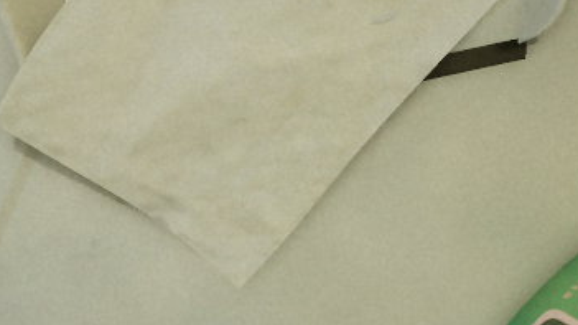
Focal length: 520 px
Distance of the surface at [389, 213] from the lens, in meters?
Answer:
0.279 m
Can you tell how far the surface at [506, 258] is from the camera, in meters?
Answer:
0.284 m
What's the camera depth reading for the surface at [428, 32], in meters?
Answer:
0.263 m
